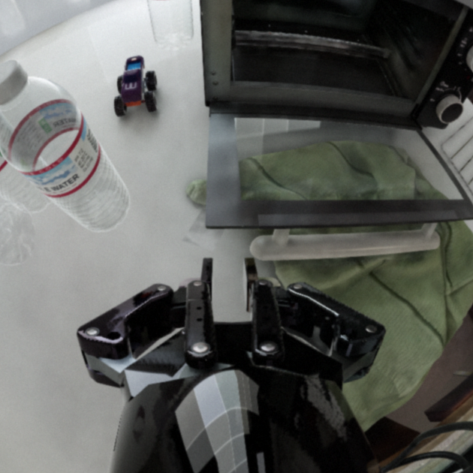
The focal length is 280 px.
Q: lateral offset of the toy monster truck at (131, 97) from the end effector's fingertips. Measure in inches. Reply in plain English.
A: To be in line with the toy monster truck at (131, 97), the fingertips should slide 4.4 inches left.
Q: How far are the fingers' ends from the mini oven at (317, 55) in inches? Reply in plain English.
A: From the fingertips, the distance to the mini oven at (317, 55) comes to 13.5 inches.
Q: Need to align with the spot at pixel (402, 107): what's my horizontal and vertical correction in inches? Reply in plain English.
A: The sideways and vertical offset from the gripper's axis to the spot at pixel (402, 107) is 9.3 inches right and 5.7 inches up.
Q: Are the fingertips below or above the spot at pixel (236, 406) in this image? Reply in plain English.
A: The fingertips appear above the spot at pixel (236, 406) in the image.
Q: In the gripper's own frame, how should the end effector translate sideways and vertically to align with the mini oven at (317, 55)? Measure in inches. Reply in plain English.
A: To center the mini oven at (317, 55) on the tool axis, the gripper moves 5.5 inches right and 8.8 inches up.
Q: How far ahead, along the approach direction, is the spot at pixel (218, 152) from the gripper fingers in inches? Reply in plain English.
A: Projected onto the approach axis, the distance from the fingertips to the spot at pixel (218, 152) comes to 3.2 inches.
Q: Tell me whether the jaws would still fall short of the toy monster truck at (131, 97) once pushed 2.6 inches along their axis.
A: Yes.
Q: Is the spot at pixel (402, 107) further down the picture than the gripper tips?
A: No.
